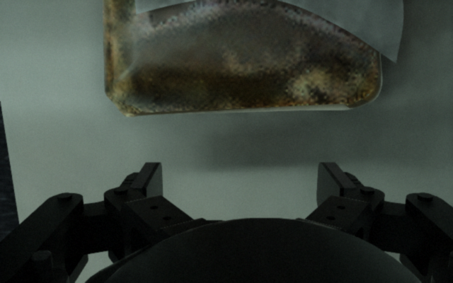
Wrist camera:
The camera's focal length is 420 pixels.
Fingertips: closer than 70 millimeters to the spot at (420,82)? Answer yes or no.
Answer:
no
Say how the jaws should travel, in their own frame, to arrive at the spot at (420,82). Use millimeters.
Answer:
right: 96, up: 43 and forward: 35
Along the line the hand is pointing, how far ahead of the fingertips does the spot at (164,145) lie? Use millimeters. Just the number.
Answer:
35
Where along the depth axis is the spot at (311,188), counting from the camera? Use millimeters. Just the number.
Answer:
238
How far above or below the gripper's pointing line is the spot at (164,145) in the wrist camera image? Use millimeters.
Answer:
up: 8
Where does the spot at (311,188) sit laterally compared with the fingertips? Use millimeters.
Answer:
right: 41
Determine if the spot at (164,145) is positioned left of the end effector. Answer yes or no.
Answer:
yes
